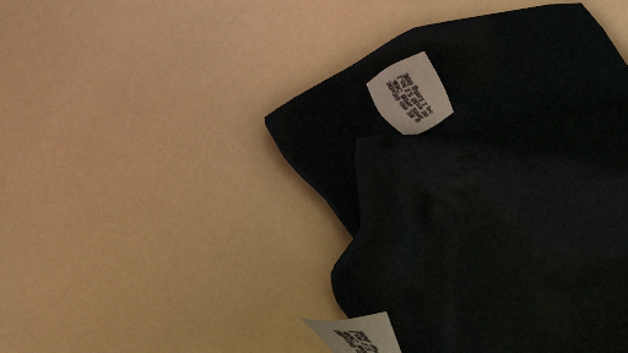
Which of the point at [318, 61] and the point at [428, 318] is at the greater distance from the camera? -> The point at [318, 61].
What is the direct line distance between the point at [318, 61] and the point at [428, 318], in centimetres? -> 16.1 centimetres.
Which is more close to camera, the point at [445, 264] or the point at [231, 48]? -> The point at [445, 264].
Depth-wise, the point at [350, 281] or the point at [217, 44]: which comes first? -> The point at [350, 281].
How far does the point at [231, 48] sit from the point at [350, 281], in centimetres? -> 14.9 centimetres.
